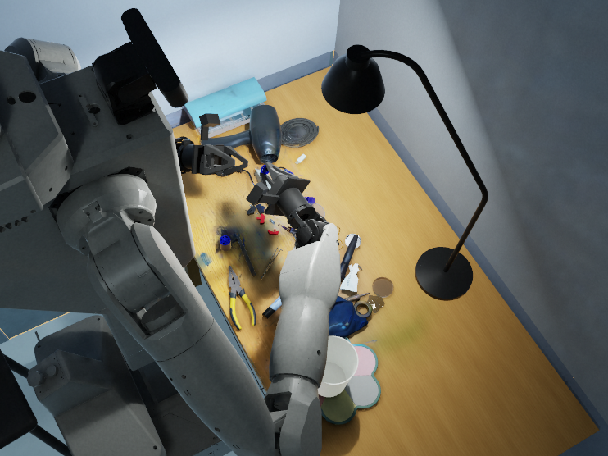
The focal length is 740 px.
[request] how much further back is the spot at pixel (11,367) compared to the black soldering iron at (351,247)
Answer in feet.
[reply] It's 1.3 feet farther away.
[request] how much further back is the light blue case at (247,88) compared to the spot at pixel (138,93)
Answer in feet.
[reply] It's 3.0 feet farther away.
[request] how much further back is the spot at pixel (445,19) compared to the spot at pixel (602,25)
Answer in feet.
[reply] It's 1.3 feet farther away.
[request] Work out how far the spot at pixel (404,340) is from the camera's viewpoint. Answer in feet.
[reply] 5.6 feet from the camera.
